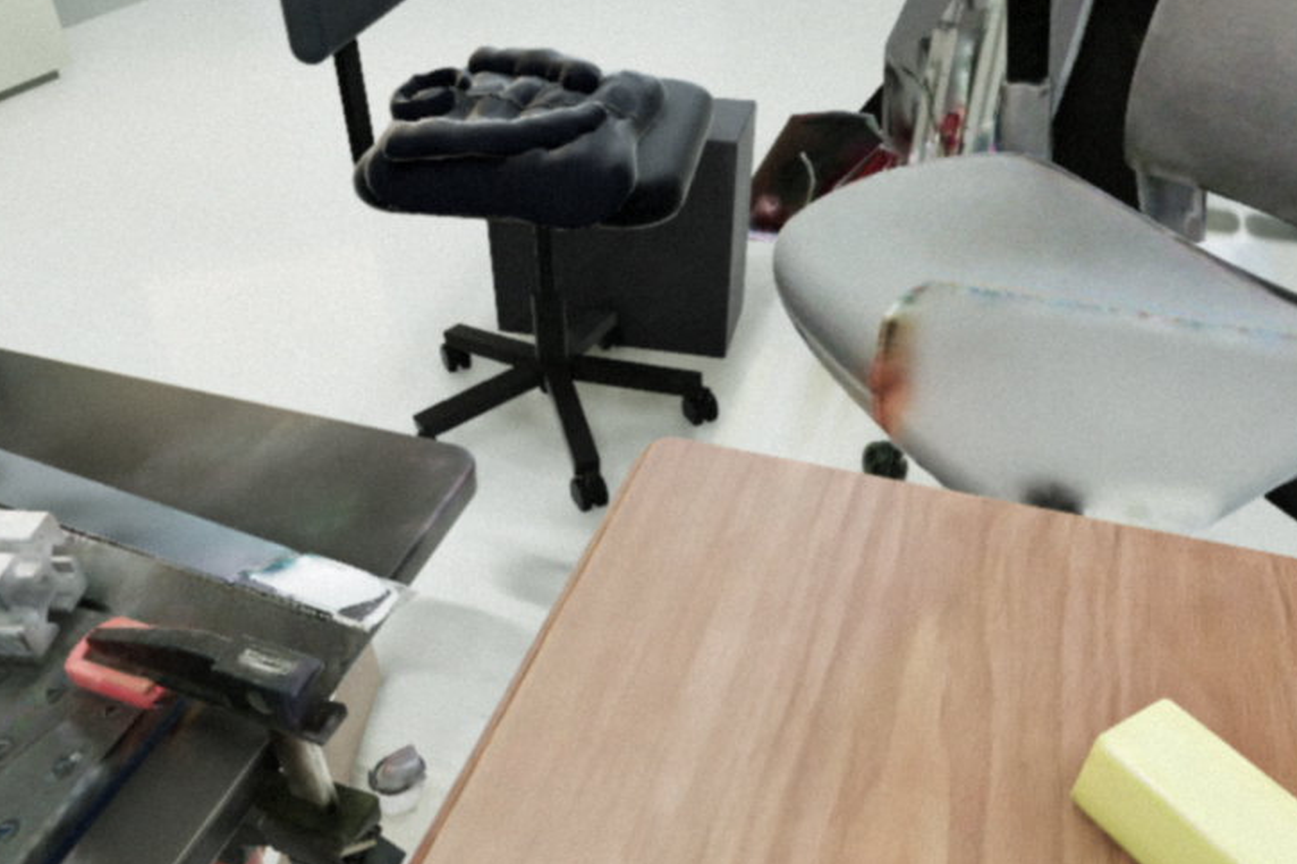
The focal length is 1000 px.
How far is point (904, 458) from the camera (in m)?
1.54
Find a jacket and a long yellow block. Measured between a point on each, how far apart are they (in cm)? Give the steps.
Jacket: pixel (457, 131), depth ≈ 123.4 cm
Long yellow block: pixel (1260, 838), depth ≈ 24.9 cm
Gap across the image ≈ 66.3 cm
Depth gap = 123.4 − 24.9 = 98.5 cm
Distance = √(gap across the image² + depth gap²) = √(66.3² + 98.5²) = 118.7 cm
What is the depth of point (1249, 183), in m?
1.02
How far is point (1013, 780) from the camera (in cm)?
29.8
